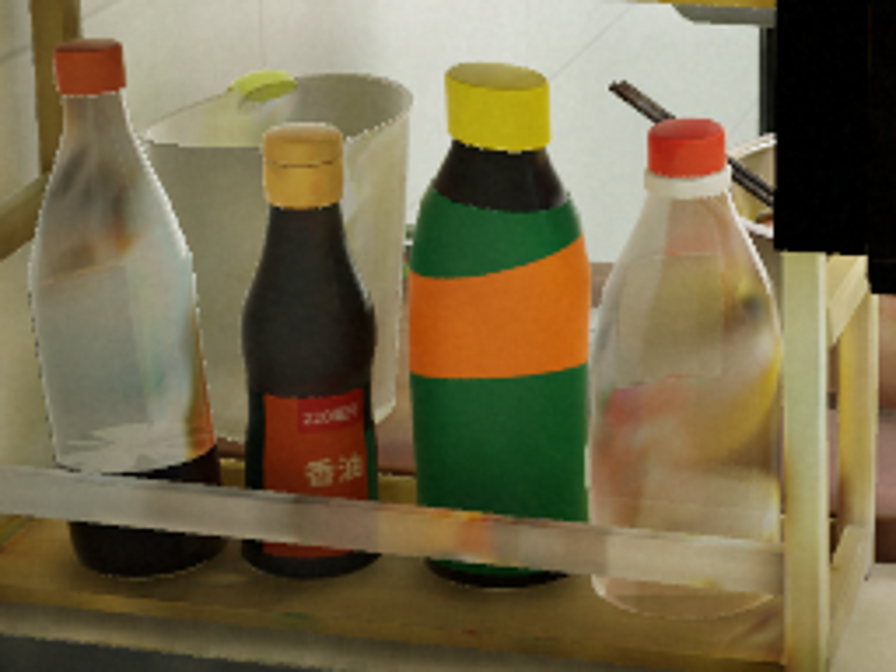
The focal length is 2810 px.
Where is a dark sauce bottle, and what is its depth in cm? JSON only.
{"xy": [320, 446], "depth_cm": 124.2}
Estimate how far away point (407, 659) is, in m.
1.202
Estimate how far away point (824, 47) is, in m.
1.019
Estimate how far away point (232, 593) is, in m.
1.240
